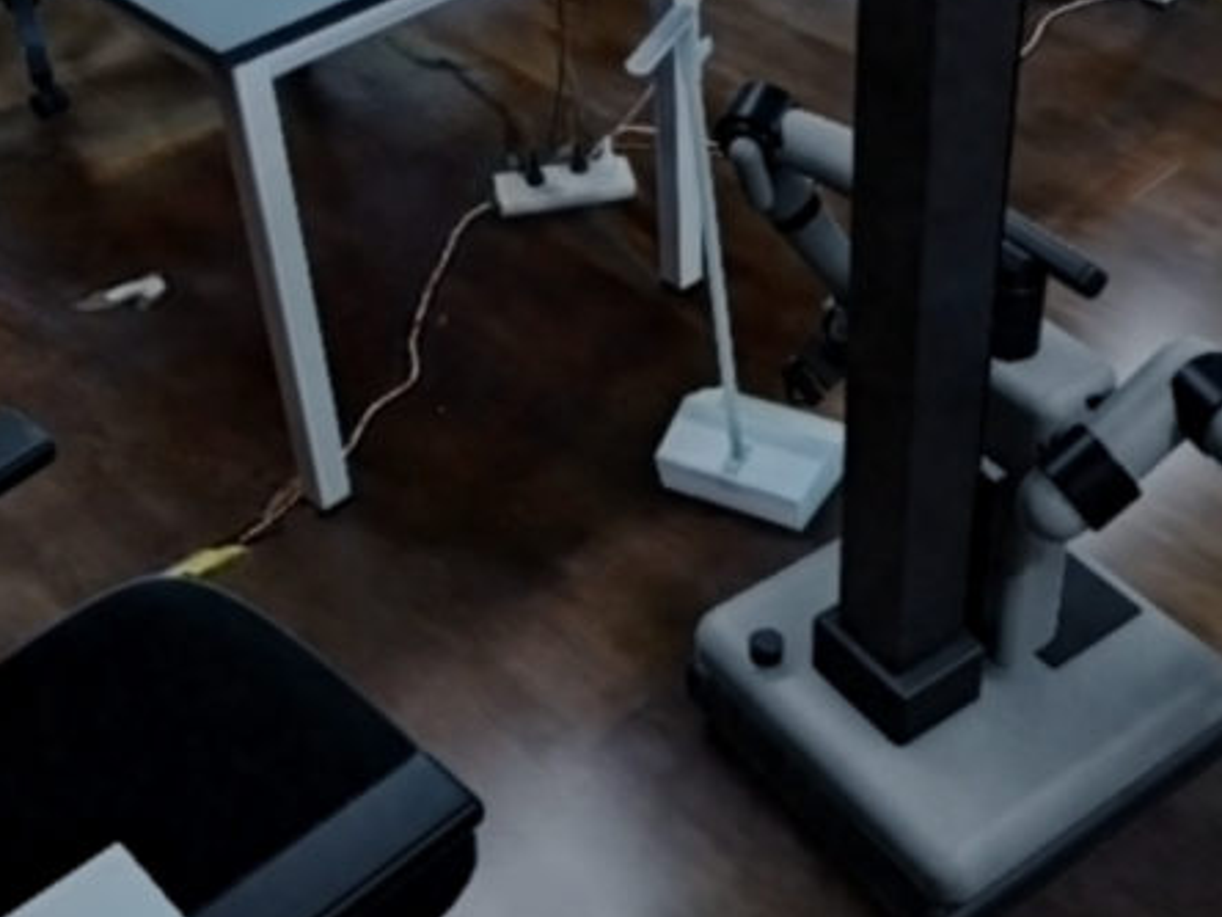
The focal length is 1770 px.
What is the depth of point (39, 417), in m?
2.755
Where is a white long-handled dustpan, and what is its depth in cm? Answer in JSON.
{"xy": [799, 466], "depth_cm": 249.0}
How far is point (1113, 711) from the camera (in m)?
1.996
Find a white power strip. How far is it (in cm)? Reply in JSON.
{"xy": [546, 191], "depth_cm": 315.1}
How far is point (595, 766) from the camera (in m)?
2.190
